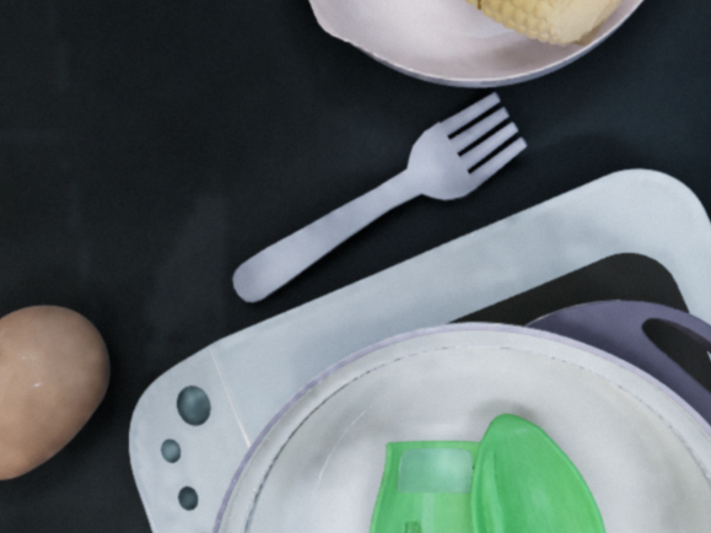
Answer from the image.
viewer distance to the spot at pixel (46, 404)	0.248 m
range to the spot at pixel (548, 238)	0.232 m
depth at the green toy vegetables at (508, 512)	0.219 m
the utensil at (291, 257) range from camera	0.269 m
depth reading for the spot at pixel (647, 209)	0.228 m
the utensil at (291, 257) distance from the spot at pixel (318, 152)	0.036 m
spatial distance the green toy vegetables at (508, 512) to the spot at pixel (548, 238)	0.073 m
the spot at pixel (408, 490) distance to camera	0.222 m
